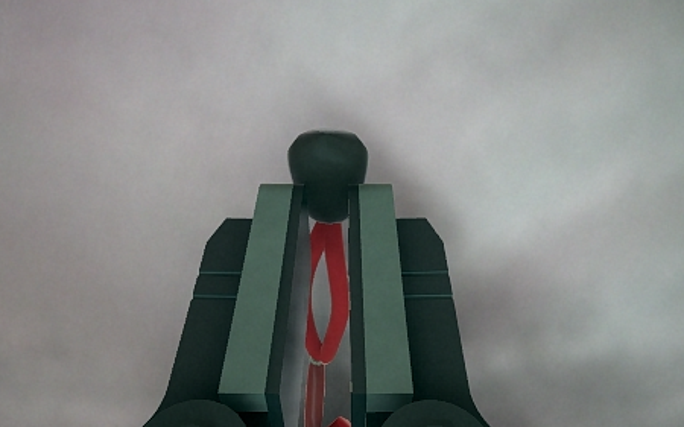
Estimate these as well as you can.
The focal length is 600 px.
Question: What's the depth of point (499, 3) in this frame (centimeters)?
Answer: 13.3 cm

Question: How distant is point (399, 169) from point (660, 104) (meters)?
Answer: 0.064 m

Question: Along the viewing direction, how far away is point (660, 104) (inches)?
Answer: 5.5 in

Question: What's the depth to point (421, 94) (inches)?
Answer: 5.5 in

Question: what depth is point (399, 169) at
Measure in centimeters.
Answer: 14.3 cm

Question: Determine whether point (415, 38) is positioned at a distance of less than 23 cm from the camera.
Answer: yes

